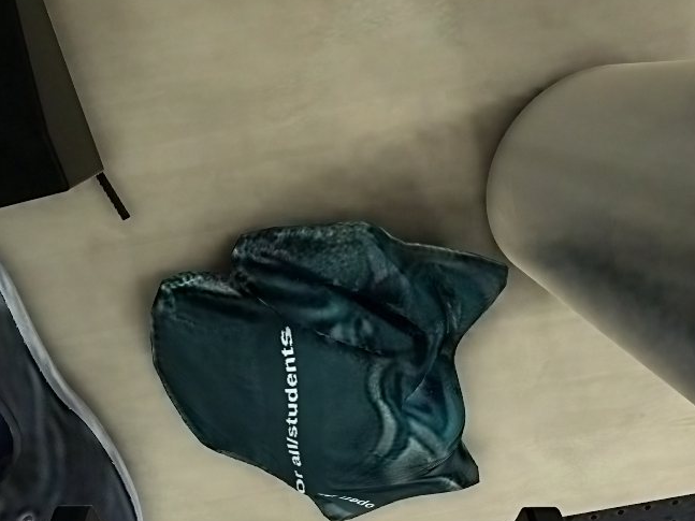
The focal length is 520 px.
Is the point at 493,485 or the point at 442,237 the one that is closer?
the point at 442,237

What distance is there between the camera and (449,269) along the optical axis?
0.247 m

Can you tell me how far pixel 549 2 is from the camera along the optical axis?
0.813ft

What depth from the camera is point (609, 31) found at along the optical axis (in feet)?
0.836

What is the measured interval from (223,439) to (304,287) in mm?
119

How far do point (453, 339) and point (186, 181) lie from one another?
157 mm

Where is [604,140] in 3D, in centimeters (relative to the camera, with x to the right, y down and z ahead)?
(8.5, -3.9, 18.7)

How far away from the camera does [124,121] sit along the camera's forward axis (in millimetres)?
240

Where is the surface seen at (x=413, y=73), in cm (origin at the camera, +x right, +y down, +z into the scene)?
(2.8, -8.3, 24.9)

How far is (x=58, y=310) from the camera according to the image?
26.2 centimetres

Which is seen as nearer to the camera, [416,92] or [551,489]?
[416,92]

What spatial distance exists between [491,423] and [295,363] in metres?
0.150

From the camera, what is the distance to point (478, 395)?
30.8 cm

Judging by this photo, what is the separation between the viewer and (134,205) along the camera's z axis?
25.1cm

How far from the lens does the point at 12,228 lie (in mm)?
247

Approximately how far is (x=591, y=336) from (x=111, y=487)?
0.281 meters

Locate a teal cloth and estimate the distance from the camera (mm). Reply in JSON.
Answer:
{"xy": [263, 348], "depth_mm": 227}

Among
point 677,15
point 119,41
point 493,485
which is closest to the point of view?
point 119,41
